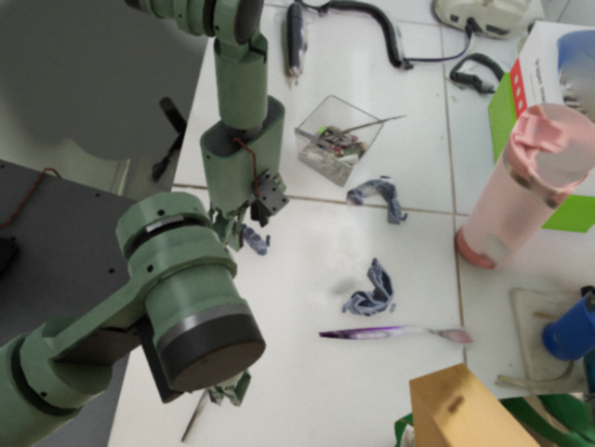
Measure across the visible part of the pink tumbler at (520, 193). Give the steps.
True size ≈ 8.3 cm
Opposite edges: (493, 169), (548, 218)
Apparent size = √((548 - 493)² + (218 - 169)²) = 74 px
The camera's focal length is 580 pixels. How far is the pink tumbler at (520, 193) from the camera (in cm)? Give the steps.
Distance from the camera = focal length × true size / apparent size = 580 × 8.3 / 74 = 65.1 cm
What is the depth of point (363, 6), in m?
1.013
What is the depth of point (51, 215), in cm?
121.2
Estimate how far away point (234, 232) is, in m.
0.679
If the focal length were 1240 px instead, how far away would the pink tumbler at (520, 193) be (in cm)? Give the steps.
Distance from the camera = focal length × true size / apparent size = 1240 × 8.3 / 74 = 139.1 cm
